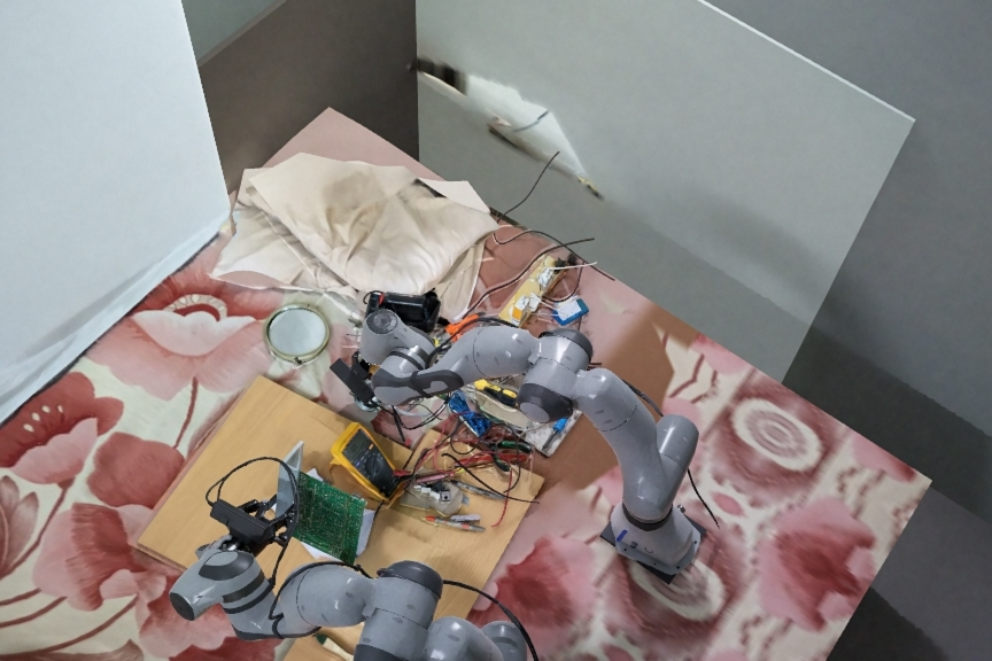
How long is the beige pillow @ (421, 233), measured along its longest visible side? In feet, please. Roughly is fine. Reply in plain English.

Somewhere around 2 feet.

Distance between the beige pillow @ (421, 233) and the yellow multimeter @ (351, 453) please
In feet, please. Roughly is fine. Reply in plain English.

About 2 feet, straight-line.

